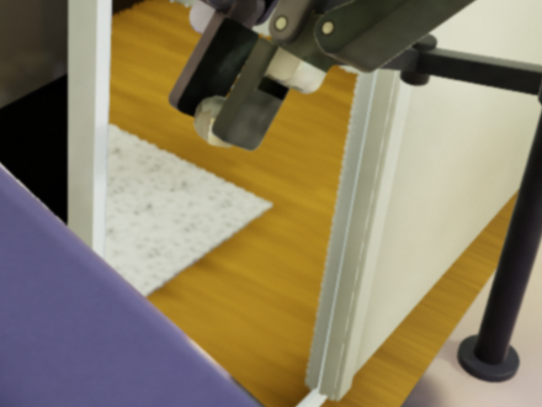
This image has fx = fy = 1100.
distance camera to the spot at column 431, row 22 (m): 0.4
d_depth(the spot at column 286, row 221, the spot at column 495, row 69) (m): 0.9
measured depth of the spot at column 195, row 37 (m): 1.5
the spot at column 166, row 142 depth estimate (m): 1.5
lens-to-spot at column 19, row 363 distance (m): 0.4
